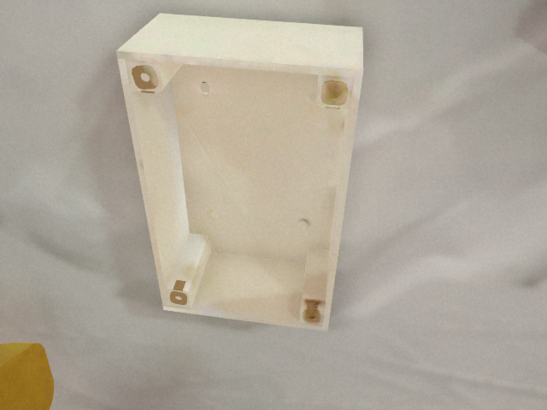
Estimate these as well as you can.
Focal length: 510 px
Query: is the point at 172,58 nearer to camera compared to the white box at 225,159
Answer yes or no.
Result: yes
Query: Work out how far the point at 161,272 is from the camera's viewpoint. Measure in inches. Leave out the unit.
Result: 8
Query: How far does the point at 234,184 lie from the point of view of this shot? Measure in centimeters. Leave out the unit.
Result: 20
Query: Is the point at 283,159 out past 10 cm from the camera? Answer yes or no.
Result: yes
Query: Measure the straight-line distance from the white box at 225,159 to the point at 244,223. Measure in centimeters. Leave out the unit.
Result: 3
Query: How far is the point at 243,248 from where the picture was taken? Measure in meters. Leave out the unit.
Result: 0.23
